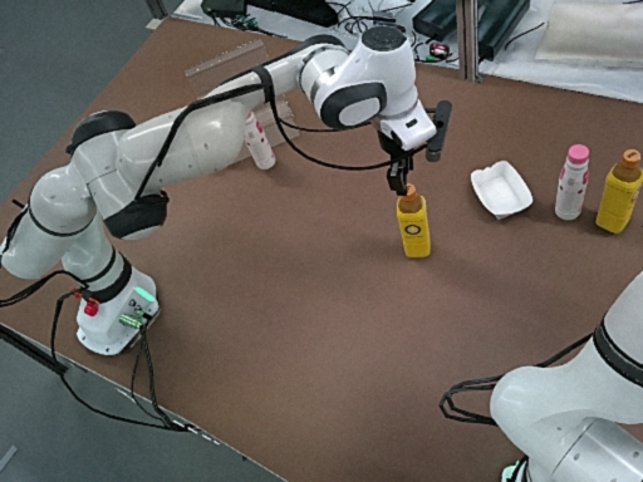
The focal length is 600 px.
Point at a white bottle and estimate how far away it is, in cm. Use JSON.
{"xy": [567, 203], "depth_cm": 133.5}
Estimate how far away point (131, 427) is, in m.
2.139
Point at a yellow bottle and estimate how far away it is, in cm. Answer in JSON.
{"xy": [407, 217], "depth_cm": 128.5}
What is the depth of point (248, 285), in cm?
148.6
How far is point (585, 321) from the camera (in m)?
1.250
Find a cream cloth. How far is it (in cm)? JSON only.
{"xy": [599, 30], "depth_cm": 167.3}
